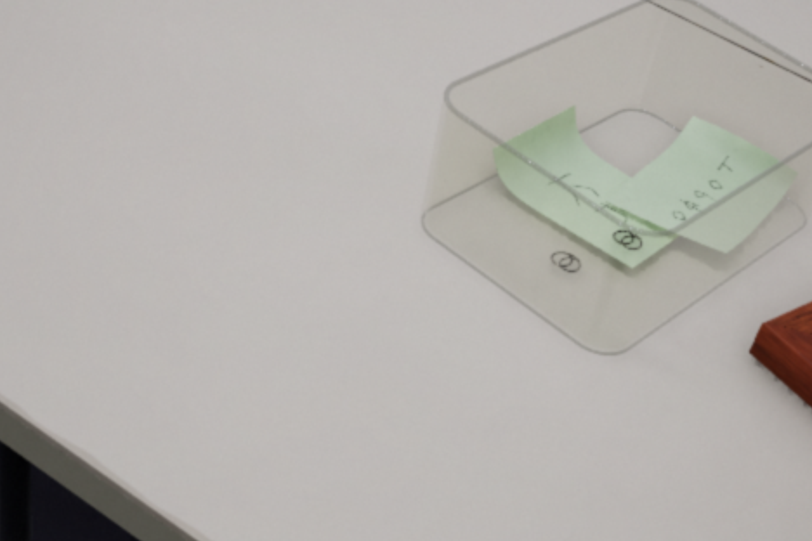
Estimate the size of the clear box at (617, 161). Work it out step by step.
Real size ≈ 13.5 cm
Edge pixels: (468, 74), (771, 251)
Size in the image = √((771 - 468)² + (251 - 74)²) = 351 px
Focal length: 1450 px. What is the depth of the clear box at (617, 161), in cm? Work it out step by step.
Depth = focal length · real size / size in the image = 1450 · 13.5 / 351 = 55.8 cm
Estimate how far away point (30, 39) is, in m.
0.57
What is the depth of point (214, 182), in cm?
52.8
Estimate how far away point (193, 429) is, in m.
0.44
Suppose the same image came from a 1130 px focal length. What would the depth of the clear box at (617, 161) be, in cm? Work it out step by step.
Depth = focal length · real size / size in the image = 1130 · 13.5 / 351 = 43.5 cm
